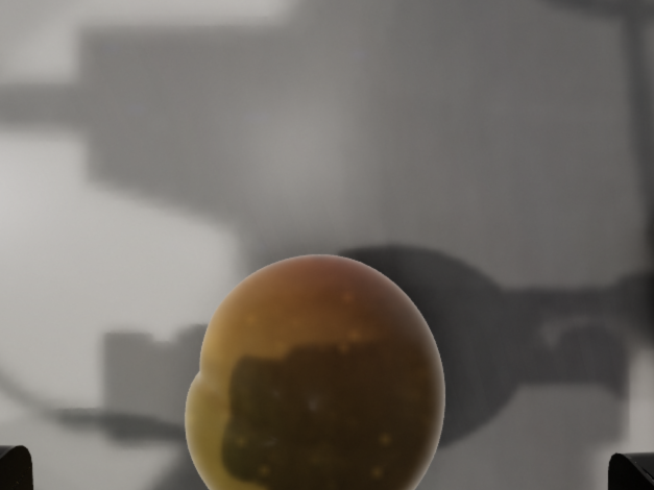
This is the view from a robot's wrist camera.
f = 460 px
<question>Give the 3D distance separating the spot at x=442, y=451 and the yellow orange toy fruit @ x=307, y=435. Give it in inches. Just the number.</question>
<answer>3.0</answer>
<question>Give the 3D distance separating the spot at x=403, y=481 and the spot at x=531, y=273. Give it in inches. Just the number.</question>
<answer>2.9</answer>
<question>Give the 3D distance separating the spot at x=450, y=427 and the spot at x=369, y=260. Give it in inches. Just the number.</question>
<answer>2.2</answer>
